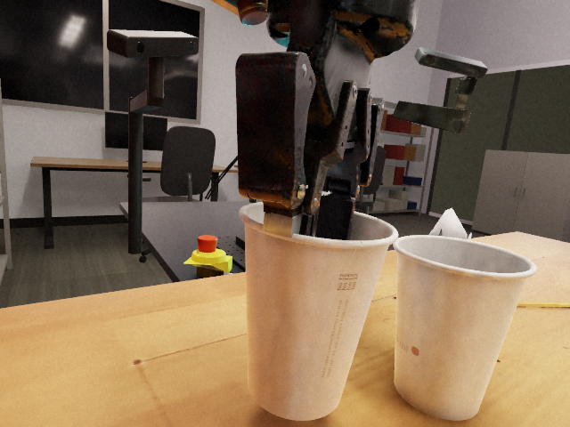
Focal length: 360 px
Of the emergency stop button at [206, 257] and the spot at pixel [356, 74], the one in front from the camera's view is the spot at pixel [356, 74].
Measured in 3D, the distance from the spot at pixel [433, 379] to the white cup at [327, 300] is 12 cm.
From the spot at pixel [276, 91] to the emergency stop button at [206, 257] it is 61 cm.
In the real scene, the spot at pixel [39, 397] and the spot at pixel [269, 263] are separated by 19 cm, point to point.
